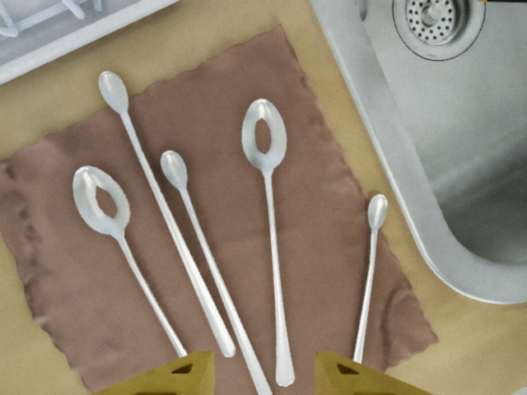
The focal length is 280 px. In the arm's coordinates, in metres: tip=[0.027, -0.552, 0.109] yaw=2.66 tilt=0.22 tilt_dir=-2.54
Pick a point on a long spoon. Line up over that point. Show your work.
Long spoon: pixel (91, 180)
Going straight down, the gripper lands at: (247, 257)
Offset right in the image ≈ -0.095 m
Offset up in the image ≈ 0.050 m
Image right, in the arm's axes = (cos(yaw), sin(yaw)) = (cos(2.66), sin(2.66)) = (-0.886, 0.463)
Image up, in the arm's axes = (-sin(yaw), cos(yaw)) = (-0.463, -0.886)
Move = offset right * image right + offset up * image up = -0.095 * (-0.886, 0.463) + 0.050 * (-0.463, -0.886) = (0.061, -0.088) m
New position = tip + move = (0.027, -0.552) + (0.061, -0.088) = (0.088, -0.640) m
Length of the move = sqrt(0.061^2 + (-0.088)^2) = 0.107 m
Lined up already (within 0.02 m)? 0.107 >= 0.02, so no
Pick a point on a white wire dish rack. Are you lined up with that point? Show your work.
White wire dish rack: pixel (45, 15)
Going straight down, the gripper lands at: (247, 257)
Offset right in the image ≈ -0.105 m
Offset up in the image ≈ 0.135 m
Image right, in the arm's axes = (cos(yaw), sin(yaw)) = (cos(2.66), sin(2.66)) = (-0.886, 0.463)
Image up, in the arm's axes = (-sin(yaw), cos(yaw)) = (-0.463, -0.886)
Move = offset right * image right + offset up * image up = -0.105 * (-0.886, 0.463) + 0.135 * (-0.463, -0.886) = (0.031, -0.168) m
New position = tip + move = (0.027, -0.552) + (0.031, -0.168) = (0.058, -0.720) m
Length of the move = sqrt(0.031^2 + (-0.168)^2) = 0.171 m
Lined up (within 0.02 m)? 0.171 >= 0.02, so no
